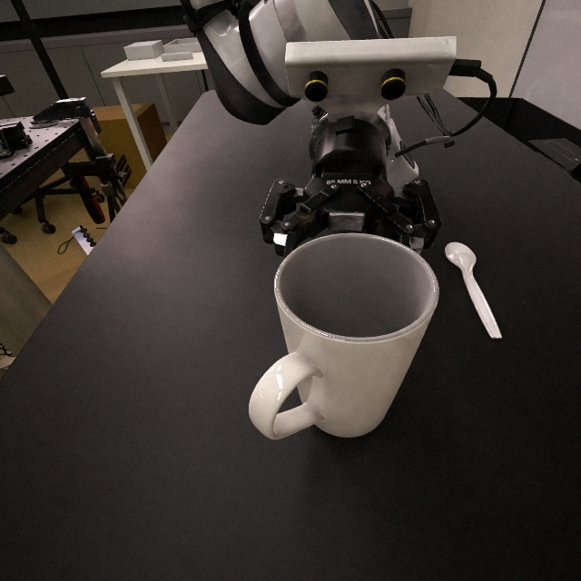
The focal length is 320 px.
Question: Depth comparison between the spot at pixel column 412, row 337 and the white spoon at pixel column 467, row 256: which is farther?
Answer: The white spoon at pixel column 467, row 256.

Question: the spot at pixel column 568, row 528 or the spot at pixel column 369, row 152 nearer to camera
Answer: The spot at pixel column 568, row 528.

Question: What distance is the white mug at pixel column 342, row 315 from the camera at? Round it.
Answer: About 0.24 m.

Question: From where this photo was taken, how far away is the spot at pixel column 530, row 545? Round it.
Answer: About 0.19 m.

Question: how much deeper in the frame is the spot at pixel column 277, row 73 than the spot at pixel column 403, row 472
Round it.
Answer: About 0.12 m.

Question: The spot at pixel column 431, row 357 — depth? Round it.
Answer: About 0.28 m.

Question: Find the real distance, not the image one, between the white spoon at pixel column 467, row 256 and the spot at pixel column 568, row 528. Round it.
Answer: About 0.24 m.

